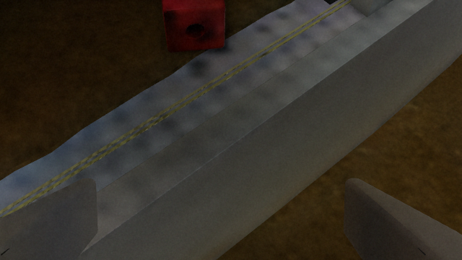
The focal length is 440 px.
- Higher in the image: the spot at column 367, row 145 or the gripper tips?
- The spot at column 367, row 145
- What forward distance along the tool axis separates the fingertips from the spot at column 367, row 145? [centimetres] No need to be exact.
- Roughly 37cm
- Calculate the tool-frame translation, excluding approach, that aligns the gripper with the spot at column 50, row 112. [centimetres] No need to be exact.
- Left by 9cm; up by 2cm
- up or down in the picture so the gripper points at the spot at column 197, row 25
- Up
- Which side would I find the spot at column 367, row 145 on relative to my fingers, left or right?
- Right
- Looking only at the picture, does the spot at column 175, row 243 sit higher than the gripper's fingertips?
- Nope
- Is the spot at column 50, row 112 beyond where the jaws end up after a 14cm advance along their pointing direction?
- Nope
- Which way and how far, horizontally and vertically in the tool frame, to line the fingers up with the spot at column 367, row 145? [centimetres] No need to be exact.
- Right by 16cm; down by 4cm
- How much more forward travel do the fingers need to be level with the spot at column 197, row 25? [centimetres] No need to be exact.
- Roughly 13cm
